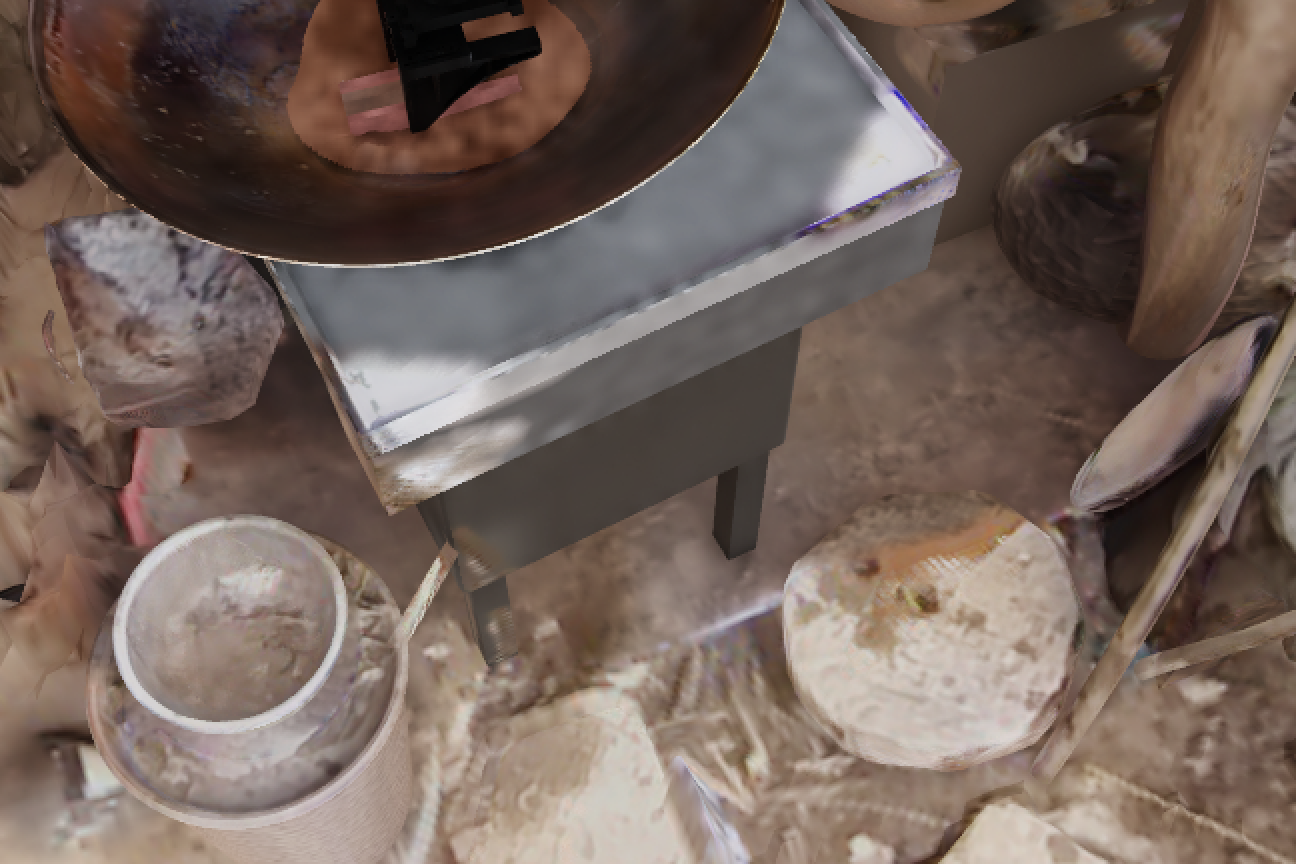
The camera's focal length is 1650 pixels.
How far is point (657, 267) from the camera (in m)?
1.11
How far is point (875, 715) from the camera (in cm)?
166.1
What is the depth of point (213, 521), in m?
1.41
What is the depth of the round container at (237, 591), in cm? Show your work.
Actual size: about 19.4 cm
Opposite edges: (114, 624), (347, 624)
Size in the image = 347 - 114 = 233 px
Depth = focal length * actual size / size in the image = 1650 * 19.4 / 233 = 137.4 cm
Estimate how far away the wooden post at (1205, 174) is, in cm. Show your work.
Actual size: about 10.9 cm
Opposite edges: (1150, 158), (1261, 190)
Size in the image = sqrt((1261 - 1150)^2 + (190 - 158)^2) = 116 px
Depth = focal length * actual size / size in the image = 1650 * 10.9 / 116 = 155.0 cm
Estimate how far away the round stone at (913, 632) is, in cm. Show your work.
Actual size: about 30.9 cm
Opposite edges: (784, 640), (1085, 623)
Size in the image = sqrt((1085 - 784)^2 + (640 - 623)^2) = 301 px
Depth = focal length * actual size / size in the image = 1650 * 30.9 / 301 = 169.4 cm
